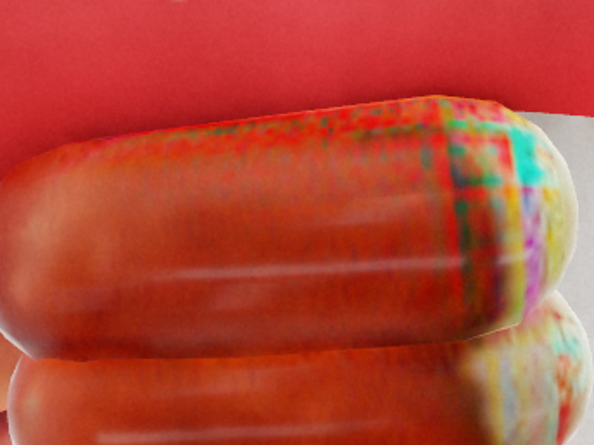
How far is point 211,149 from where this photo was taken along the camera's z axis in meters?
0.076

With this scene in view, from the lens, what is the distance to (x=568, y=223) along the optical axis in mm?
75

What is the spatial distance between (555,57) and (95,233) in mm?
44

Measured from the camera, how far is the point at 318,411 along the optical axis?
78 mm

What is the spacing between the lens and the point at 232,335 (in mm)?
76

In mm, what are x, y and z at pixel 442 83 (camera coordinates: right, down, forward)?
(13, -13, 79)

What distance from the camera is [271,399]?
7.8cm

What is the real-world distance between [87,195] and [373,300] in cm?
2.7

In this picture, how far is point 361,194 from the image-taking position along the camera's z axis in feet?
0.235

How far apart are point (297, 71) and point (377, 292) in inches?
0.89

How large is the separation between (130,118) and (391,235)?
29mm

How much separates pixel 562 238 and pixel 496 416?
1.8cm

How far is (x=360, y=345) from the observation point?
78 millimetres

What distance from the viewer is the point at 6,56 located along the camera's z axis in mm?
80

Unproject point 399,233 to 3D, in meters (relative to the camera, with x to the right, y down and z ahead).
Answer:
(0.009, 0.001, 0.071)

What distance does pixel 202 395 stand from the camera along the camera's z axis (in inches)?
3.07

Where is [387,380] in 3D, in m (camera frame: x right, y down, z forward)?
(0.008, 0.015, 0.079)

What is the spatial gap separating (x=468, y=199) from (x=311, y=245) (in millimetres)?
14
